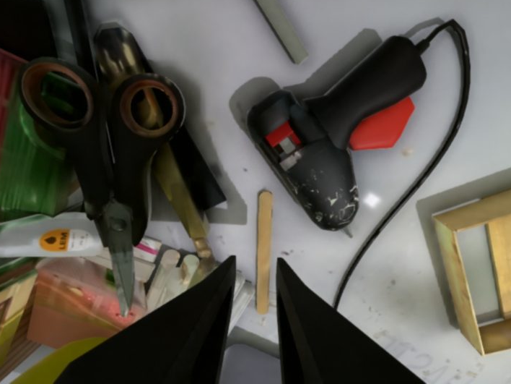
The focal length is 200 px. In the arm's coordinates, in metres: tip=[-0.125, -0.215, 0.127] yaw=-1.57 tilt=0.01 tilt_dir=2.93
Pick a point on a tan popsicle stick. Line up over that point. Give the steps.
Tan popsicle stick: at (264, 289)
Where the gripper would land: (258, 234)
Offset right in the image: about 0.006 m
Offset up in the image: about -0.046 m
Image right, in the arm's axes = (cos(yaw), sin(yaw)) = (cos(-1.57), sin(-1.57)) = (0.001, -1.000)
Image up, in the arm's axes = (-sin(yaw), cos(yaw)) = (1.000, 0.001)
Move = offset right * image right + offset up * image up = 0.006 * (0.001, -1.000) + (-0.046) * (1.000, 0.001) = (-0.046, -0.006) m
New position = tip + move = (-0.125, -0.215) + (-0.046, -0.006) = (-0.171, -0.221) m
Length of the move = sqrt((-0.046)^2 + (-0.006)^2) = 0.046 m
Lined up before moving (within 0.02 m)? 0.046 >= 0.02, so no
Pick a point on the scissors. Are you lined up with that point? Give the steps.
Scissors: at (116, 198)
Where the gripper would land: (258, 234)
Offset right in the image: about -0.076 m
Offset up in the image: about 0.033 m
Image right, in the arm's axes = (cos(yaw), sin(yaw)) = (cos(-1.57), sin(-1.57)) = (0.001, -1.000)
Image up, in the arm's axes = (-sin(yaw), cos(yaw)) = (1.000, 0.001)
Move = offset right * image right + offset up * image up = -0.076 * (0.001, -1.000) + 0.033 * (1.000, 0.001) = (0.033, 0.076) m
New position = tip + move = (-0.125, -0.215) + (0.033, 0.076) = (-0.092, -0.139) m
Length of the move = sqrt(0.033^2 + 0.076^2) = 0.083 m
Lined up (within 0.02 m)? 0.083 >= 0.02, so no
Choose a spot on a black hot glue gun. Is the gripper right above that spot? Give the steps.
Black hot glue gun: at (318, 167)
Where the gripper would land: (258, 234)
Offset right in the image: about 0.030 m
Offset up in the image: about 0.053 m
Image right, in the arm's axes = (cos(yaw), sin(yaw)) = (cos(-1.57), sin(-1.57)) = (0.001, -1.000)
Image up, in the arm's axes = (-sin(yaw), cos(yaw)) = (1.000, 0.001)
Move = offset right * image right + offset up * image up = 0.030 * (0.001, -1.000) + 0.053 * (1.000, 0.001) = (0.053, -0.030) m
New position = tip + move = (-0.125, -0.215) + (0.053, -0.030) = (-0.072, -0.245) m
Length of the move = sqrt(0.053^2 + (-0.030)^2) = 0.061 m
Lined up (within 0.02 m)? 0.061 >= 0.02, so no
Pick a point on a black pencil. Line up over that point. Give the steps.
Black pencil: at (76, 23)
Where the gripper would land: (258, 234)
Offset right in the image: about -0.094 m
Offset up in the image: about 0.118 m
Image right, in the arm's axes = (cos(yaw), sin(yaw)) = (cos(-1.57), sin(-1.57)) = (0.001, -1.000)
Image up, in the arm's axes = (-sin(yaw), cos(yaw)) = (1.000, 0.001)
Move = offset right * image right + offset up * image up = -0.094 * (0.001, -1.000) + 0.118 * (1.000, 0.001) = (0.118, 0.094) m
New position = tip + move = (-0.125, -0.215) + (0.118, 0.094) = (-0.007, -0.121) m
Length of the move = sqrt(0.118^2 + 0.094^2) = 0.151 m
Lined up before moving (within 0.02 m)? 0.151 >= 0.02, so no
